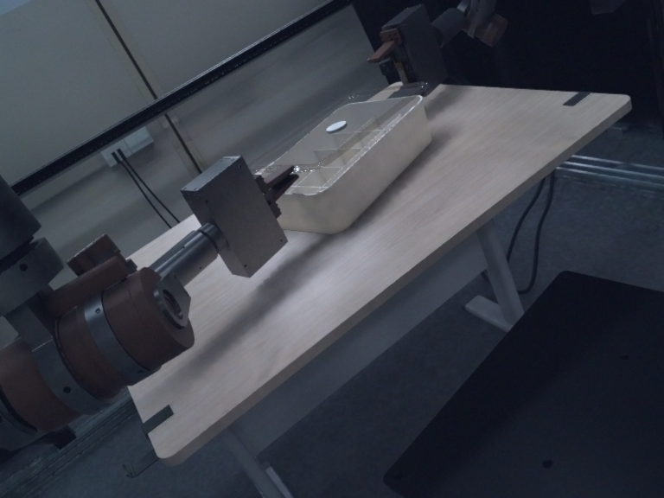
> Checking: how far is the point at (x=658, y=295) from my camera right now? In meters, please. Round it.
0.9 meters
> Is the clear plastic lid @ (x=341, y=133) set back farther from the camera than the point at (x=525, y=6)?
No
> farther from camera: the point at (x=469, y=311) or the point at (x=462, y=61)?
The point at (x=462, y=61)
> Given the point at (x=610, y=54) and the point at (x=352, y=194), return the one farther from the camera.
The point at (x=610, y=54)
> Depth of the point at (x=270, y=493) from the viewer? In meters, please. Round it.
1.2 meters
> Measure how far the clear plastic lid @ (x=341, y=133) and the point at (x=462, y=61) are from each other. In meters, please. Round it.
1.6 meters
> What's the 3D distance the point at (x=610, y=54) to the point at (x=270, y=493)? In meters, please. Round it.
1.6 meters
